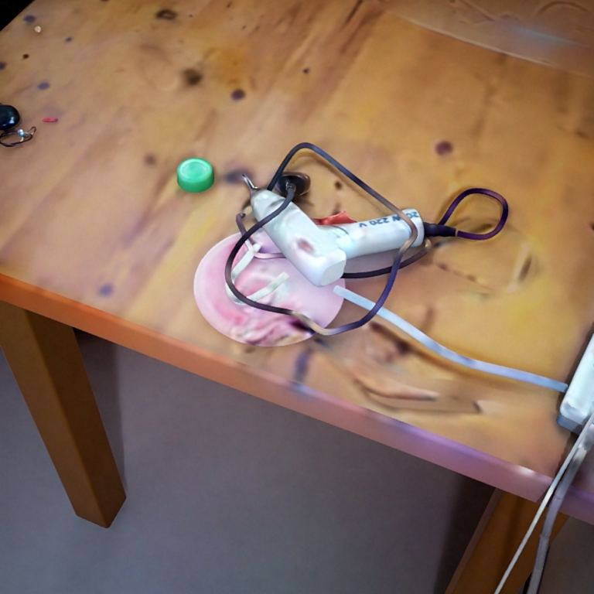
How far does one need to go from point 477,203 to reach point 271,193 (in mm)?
171

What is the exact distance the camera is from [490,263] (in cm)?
65.8

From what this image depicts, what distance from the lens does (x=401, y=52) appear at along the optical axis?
0.816m

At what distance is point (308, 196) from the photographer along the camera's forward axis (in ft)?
2.288

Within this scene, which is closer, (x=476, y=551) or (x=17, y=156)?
(x=17, y=156)

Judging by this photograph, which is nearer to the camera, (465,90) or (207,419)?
(465,90)

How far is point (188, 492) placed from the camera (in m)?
1.307

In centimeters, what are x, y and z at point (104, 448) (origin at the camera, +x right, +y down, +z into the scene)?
(-25.9, 20.3, 114.4)

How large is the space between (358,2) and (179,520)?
795 millimetres

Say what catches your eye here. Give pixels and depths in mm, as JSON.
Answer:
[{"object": "white glue gun", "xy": [318, 262], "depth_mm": 612}, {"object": "green bottle cap", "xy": [203, 179], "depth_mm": 689}]

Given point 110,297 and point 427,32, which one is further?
point 427,32

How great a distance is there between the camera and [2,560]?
48.64 inches

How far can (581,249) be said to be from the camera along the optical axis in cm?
66.9

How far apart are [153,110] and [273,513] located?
73.1 centimetres

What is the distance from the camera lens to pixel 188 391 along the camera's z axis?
1.415 meters

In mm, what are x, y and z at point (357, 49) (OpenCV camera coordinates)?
(58, -238, 818)

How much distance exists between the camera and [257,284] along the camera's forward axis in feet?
2.092

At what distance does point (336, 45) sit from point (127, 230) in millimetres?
298
